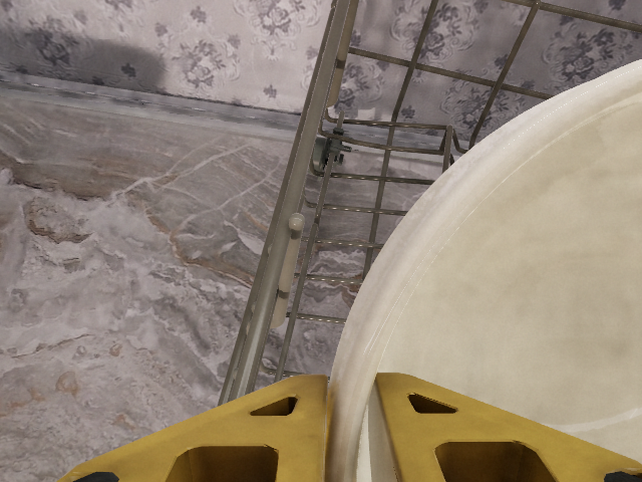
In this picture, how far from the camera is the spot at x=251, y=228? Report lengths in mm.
~487 mm.
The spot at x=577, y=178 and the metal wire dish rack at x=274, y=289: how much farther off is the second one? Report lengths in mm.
~64 mm.
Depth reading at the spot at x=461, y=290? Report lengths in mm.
~129 mm.
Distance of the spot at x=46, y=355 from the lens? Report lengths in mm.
~413 mm.
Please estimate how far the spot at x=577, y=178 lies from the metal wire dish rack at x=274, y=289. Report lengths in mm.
~91 mm.
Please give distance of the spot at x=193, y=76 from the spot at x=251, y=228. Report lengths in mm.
~146 mm.
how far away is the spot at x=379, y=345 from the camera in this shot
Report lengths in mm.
~78 mm.
